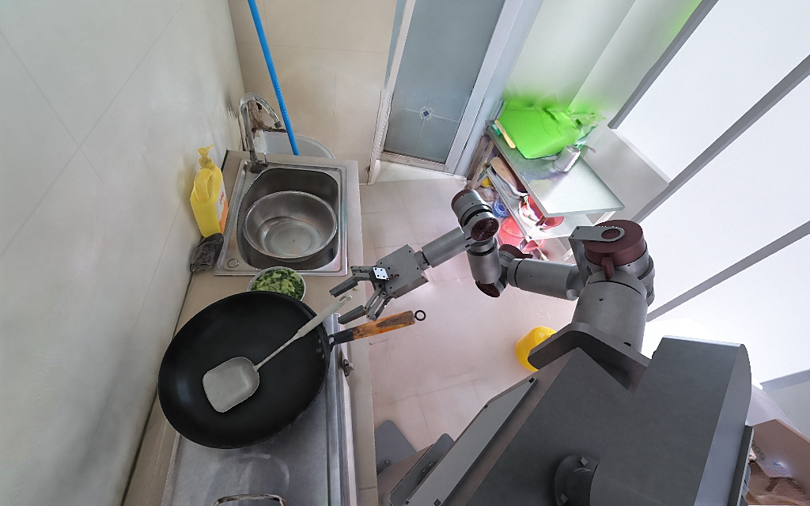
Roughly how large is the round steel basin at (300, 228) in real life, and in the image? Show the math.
Real size ~ 34.0 cm
Edges: (242, 226), (336, 226)
Apparent size = 336 - 242 = 94 px
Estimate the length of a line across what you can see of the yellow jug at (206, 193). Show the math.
Real size ~ 21.1 cm
Edges: (202, 167), (214, 233)
Apparent size = sqrt((214 - 202)**2 + (233 - 167)**2) = 67 px
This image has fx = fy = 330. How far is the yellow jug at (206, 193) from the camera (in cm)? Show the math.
Depth = focal length * real size / apparent size = 330 * 21.1 / 67 = 103.9 cm
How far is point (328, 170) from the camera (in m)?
1.40
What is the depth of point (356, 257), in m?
1.15
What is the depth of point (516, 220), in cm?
197.8
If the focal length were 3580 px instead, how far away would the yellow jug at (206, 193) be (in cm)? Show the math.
Depth = focal length * real size / apparent size = 3580 * 21.1 / 67 = 1127.4 cm
